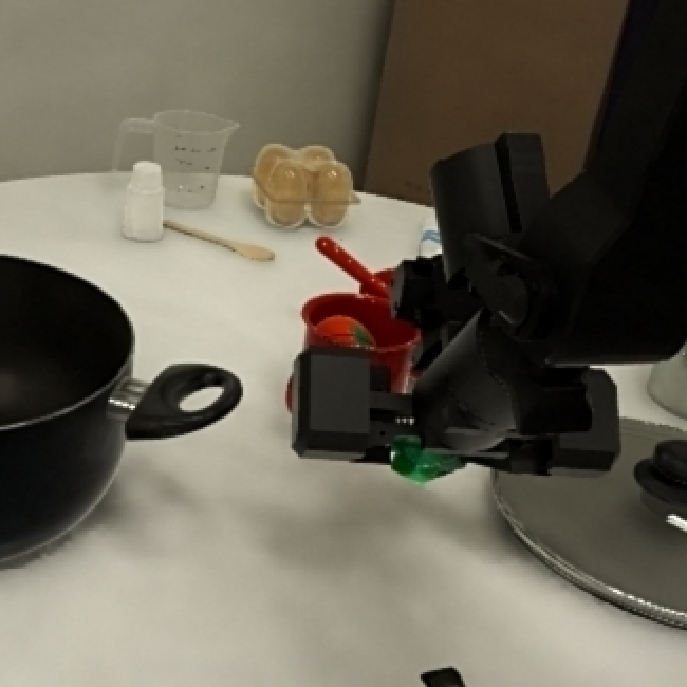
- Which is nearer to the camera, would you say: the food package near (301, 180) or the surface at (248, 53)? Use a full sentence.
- Comparing the food package near (301, 180) and the surface at (248, 53), the smaller distance from the camera belongs to the food package near (301, 180).
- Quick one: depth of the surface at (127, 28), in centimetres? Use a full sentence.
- The z-distance from the camera to the surface at (127, 28) is 143.4 centimetres.
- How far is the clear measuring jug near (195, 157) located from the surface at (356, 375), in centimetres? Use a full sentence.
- A string stretched from the clear measuring jug near (195, 157) to the surface at (356, 375) would measure 60.3 centimetres.
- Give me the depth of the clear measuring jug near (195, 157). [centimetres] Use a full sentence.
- Measured from the camera, the clear measuring jug near (195, 157) is 116.3 centimetres away.
